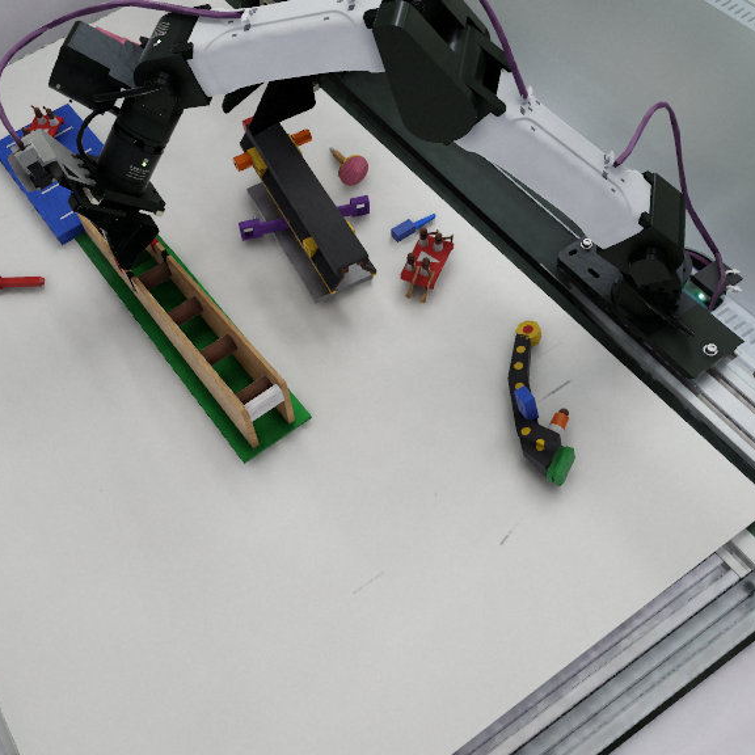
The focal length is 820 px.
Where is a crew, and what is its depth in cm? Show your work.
Position in the image: (425, 252)
Edge pixels: (407, 297), (440, 232)
Span in the image = √((440 − 407)² + (297 − 232)²) = 73 px
Actual span ≈ 8.1 cm
Depth = focal length × actual span ÷ span in the image = 820 × 8.1 ÷ 73 = 91.0 cm
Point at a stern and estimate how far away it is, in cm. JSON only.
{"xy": [549, 452], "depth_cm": 79.2}
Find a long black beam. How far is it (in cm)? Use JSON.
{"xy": [291, 165], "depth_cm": 94.6}
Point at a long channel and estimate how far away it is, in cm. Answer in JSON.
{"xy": [295, 223], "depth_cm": 93.8}
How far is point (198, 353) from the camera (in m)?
0.850
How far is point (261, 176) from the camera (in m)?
0.985
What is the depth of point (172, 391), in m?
0.918
